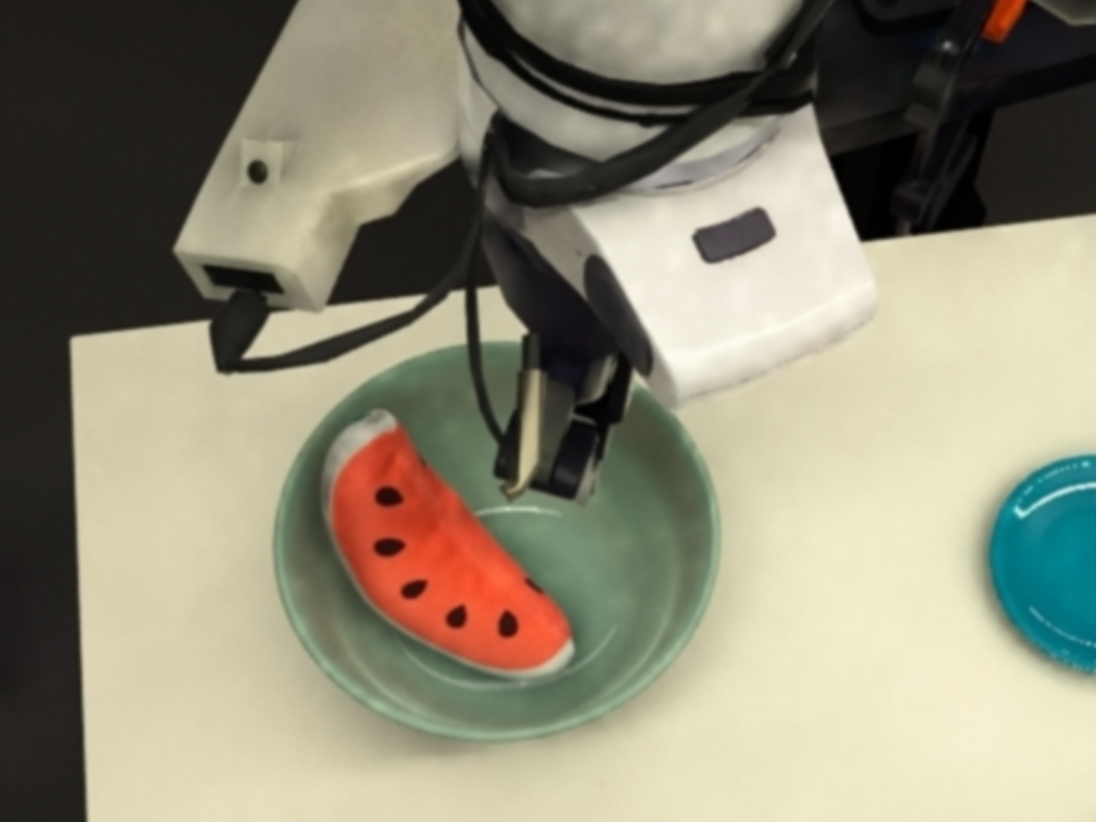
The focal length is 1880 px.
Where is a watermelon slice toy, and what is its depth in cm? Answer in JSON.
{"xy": [436, 592], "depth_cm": 72.6}
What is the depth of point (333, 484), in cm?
70.2
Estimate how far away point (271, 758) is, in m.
0.755
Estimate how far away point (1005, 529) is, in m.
0.800
